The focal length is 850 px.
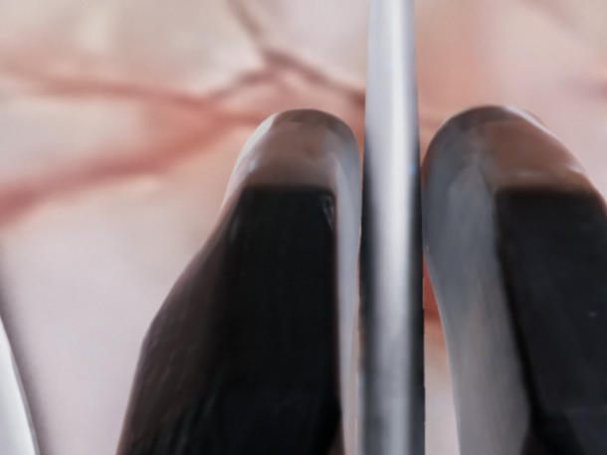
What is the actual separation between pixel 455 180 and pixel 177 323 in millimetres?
39

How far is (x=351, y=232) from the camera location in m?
0.091

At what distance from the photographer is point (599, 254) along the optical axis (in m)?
0.068

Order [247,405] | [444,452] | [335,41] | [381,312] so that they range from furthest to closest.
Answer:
[335,41] → [444,452] → [381,312] → [247,405]

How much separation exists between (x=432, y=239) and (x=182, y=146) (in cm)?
7.6

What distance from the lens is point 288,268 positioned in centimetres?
6.7

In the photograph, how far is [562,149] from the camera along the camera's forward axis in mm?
87

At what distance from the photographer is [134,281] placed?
6.07 inches

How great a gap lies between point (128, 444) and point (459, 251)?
41mm

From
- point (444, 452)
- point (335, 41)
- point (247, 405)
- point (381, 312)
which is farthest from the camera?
point (335, 41)

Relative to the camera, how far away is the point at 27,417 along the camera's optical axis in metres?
0.144

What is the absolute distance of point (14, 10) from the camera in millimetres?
170

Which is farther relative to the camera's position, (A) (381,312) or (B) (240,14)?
(B) (240,14)

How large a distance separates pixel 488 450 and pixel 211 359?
26mm

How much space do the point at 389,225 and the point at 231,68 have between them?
7.6 centimetres

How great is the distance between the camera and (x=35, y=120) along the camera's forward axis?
163 mm

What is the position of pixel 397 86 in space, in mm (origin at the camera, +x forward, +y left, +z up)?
(103, -12, 17)

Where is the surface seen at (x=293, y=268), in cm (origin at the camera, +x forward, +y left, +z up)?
(6.7, 0.1, -0.3)

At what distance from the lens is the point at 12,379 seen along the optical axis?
5.69 inches

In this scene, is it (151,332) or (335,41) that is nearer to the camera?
(151,332)

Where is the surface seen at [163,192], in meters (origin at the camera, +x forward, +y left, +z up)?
(0.159, 0.026, 0.007)

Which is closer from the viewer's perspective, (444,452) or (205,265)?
(205,265)

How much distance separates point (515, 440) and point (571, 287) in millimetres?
13
